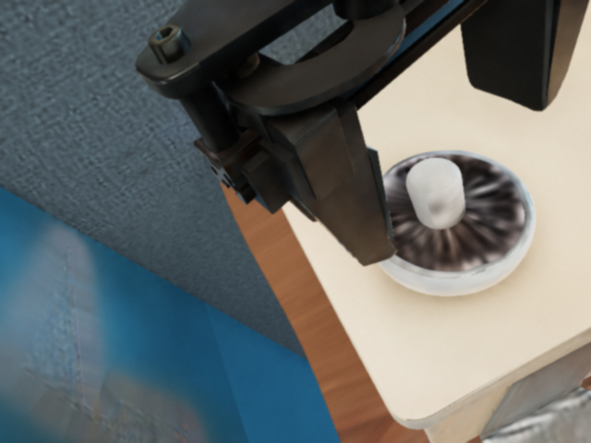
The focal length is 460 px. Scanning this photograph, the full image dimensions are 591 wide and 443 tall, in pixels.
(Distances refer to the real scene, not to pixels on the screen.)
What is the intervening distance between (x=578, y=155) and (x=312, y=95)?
0.12 meters

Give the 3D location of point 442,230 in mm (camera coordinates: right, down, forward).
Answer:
(40, 2, 125)

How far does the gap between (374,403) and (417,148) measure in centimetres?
12.8

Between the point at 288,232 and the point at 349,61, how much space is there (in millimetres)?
236

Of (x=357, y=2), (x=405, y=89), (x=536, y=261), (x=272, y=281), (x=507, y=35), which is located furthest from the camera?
(x=272, y=281)

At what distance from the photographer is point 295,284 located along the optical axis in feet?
0.90

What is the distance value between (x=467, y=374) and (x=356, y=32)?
94 mm

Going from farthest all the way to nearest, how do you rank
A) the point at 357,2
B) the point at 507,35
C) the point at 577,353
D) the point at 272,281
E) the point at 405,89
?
the point at 272,281
the point at 405,89
the point at 577,353
the point at 507,35
the point at 357,2

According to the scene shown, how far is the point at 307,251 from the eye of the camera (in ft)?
0.52

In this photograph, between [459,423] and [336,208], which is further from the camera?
[459,423]

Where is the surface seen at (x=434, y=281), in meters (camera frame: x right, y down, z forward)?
(0.036, 0.016, 0.120)

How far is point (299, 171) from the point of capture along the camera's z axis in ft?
0.23

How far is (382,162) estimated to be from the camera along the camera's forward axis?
0.561ft

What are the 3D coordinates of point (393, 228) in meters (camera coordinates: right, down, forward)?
(0.028, 0.002, 0.131)

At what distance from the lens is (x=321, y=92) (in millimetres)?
62

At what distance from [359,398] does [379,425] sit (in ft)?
0.05

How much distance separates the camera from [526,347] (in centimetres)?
12.0

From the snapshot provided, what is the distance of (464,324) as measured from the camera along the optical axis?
128 mm

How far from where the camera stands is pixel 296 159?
0.07 m

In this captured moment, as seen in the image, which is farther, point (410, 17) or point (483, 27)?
point (483, 27)

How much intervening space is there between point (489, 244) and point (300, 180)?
0.07 meters

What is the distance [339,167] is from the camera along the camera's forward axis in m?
0.07
